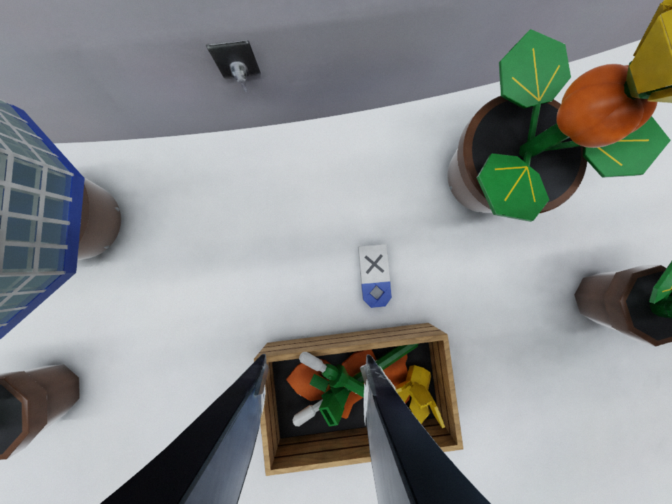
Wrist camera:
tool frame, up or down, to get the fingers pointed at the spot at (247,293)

down

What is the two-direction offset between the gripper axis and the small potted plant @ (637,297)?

right 21.9 centimeters, down 1.6 centimeters

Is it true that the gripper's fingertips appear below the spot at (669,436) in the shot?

no

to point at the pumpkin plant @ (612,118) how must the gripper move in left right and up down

right 13.2 centimeters, up 9.4 centimeters

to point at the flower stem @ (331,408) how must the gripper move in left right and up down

right 0.5 centimeters, down 8.2 centimeters

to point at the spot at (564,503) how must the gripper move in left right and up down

right 19.7 centimeters, down 19.1 centimeters

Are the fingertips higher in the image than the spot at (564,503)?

yes

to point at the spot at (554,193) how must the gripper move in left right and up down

right 15.6 centimeters, up 5.2 centimeters

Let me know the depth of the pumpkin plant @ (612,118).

11.4 centimeters

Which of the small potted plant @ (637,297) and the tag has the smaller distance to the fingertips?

the tag

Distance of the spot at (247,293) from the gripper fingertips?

13.1 centimeters

